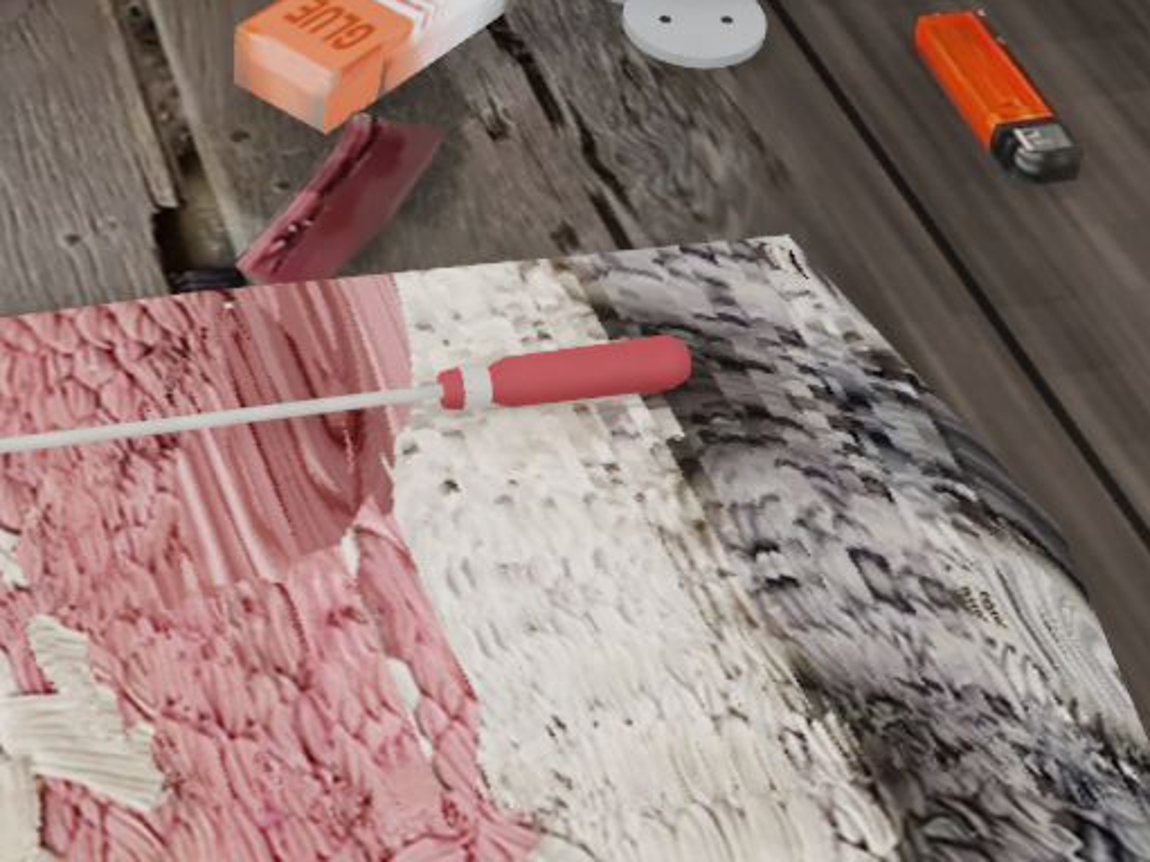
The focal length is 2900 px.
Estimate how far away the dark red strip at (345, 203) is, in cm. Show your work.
True size ≈ 2.8 cm
Edges: (306, 173), (380, 231)
Size in pixels = √((380 − 306)² + (231 − 173)²) = 94 px
Depth = focal length × true size ÷ size in pixels = 2900 × 2.8 ÷ 94 = 86.4 cm
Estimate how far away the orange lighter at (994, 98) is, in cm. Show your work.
True size ≈ 2.6 cm
Edges: (963, 121), (1029, 74)
Size in pixels = √((1029 − 963)² + (121 − 74)²) = 81 px
Depth = focal length × true size ÷ size in pixels = 2900 × 2.6 ÷ 81 = 93.1 cm
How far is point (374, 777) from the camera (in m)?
0.662
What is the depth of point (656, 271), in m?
0.811
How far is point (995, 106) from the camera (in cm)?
89.5
